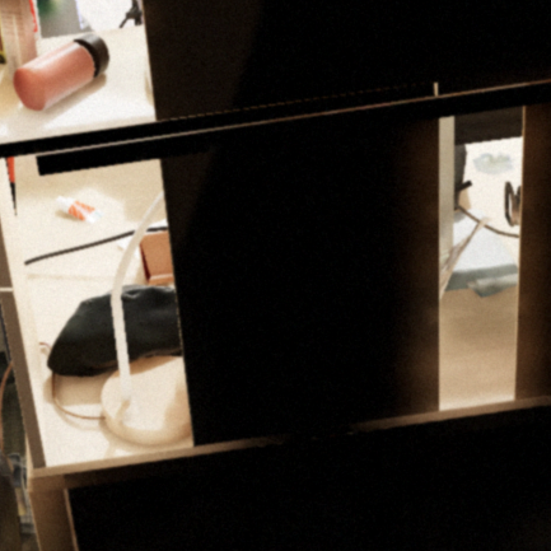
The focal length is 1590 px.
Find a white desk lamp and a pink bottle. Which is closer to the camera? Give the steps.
White desk lamp: pixel (132, 397), depth ≈ 204.6 cm
Pink bottle: pixel (90, 50), depth ≈ 179.9 cm
Compare the depths: 179.9 < 204.6
Closer: pink bottle
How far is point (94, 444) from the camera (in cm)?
201.8
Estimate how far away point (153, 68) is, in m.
1.687
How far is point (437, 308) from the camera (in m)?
1.906
